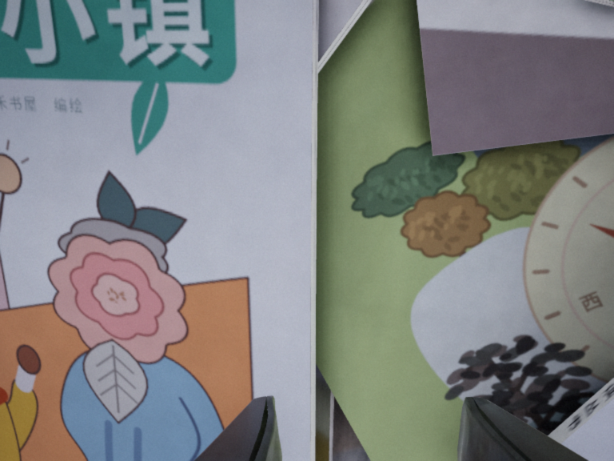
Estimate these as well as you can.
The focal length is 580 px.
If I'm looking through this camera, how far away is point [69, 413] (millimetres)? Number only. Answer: 177
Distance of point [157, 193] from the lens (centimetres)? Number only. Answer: 14.2
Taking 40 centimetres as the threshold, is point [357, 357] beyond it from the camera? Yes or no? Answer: No
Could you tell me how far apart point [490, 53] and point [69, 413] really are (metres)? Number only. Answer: 0.155
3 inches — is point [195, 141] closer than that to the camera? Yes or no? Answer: No
